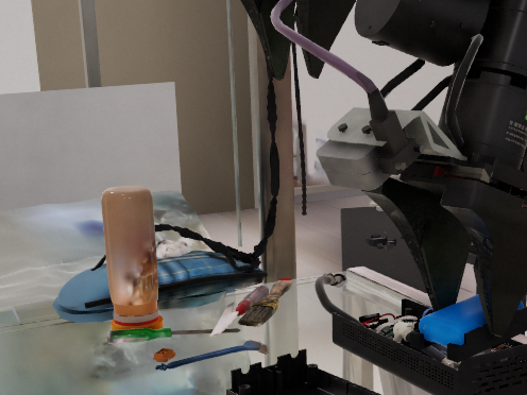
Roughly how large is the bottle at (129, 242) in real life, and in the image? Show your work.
Physical span ≈ 13.8 cm
Edges: (125, 185), (136, 325)
Apparent span = √((136 − 125)² + (325 − 185)²) = 140 px
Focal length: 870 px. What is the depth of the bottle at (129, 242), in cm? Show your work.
Depth = focal length × physical span / apparent span = 870 × 13.8 / 140 = 85.8 cm
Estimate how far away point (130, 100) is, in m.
1.954
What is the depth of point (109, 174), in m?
1.982
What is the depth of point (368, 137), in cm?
50.5
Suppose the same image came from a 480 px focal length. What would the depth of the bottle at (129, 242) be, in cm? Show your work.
Depth = focal length × physical span / apparent span = 480 × 13.8 / 140 = 47.3 cm
